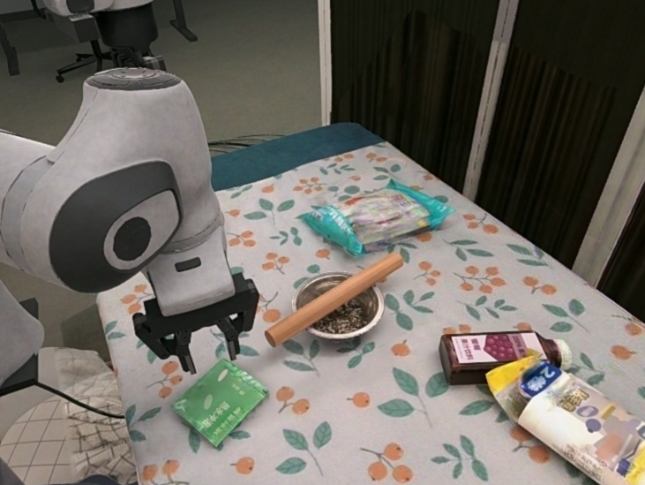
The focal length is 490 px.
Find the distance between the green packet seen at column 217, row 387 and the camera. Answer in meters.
0.646 m
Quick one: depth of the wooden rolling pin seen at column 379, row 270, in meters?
0.730 m
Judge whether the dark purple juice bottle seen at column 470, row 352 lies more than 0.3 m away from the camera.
yes
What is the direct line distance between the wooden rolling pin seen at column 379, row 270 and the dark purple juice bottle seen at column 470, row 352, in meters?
0.171 m
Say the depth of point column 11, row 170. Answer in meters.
0.329 m
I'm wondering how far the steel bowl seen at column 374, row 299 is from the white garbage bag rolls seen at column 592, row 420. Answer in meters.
0.307 m
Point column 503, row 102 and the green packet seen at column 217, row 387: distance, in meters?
1.034 m
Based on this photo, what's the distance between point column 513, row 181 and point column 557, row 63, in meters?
0.323 m
